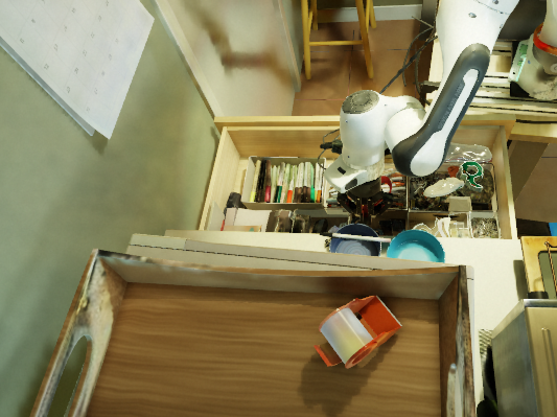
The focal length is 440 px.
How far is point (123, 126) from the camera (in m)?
0.865
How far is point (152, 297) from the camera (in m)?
0.632
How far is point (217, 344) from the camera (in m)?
0.590
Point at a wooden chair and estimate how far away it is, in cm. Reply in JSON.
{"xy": [305, 17], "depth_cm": 213.0}
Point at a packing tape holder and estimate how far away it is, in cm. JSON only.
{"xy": [337, 329], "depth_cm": 51.8}
